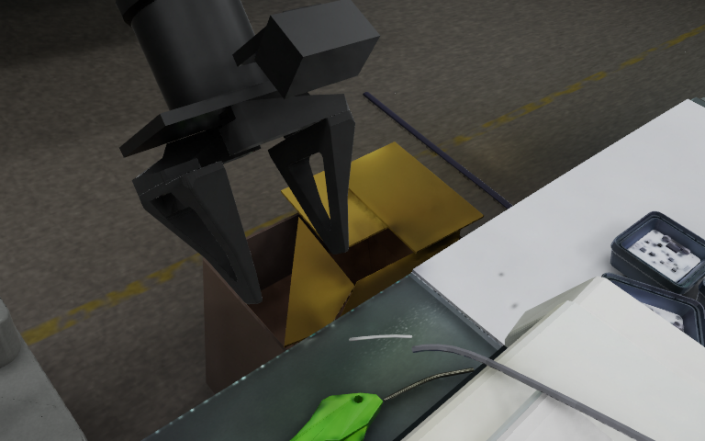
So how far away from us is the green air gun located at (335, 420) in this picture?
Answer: 22 inches
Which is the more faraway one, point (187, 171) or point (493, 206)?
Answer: point (493, 206)
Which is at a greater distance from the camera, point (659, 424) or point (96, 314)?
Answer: point (96, 314)
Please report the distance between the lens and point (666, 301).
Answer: 28 inches
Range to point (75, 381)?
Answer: 55 inches
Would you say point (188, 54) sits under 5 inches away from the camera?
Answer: no
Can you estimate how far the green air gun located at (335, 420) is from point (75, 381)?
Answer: 42 inches
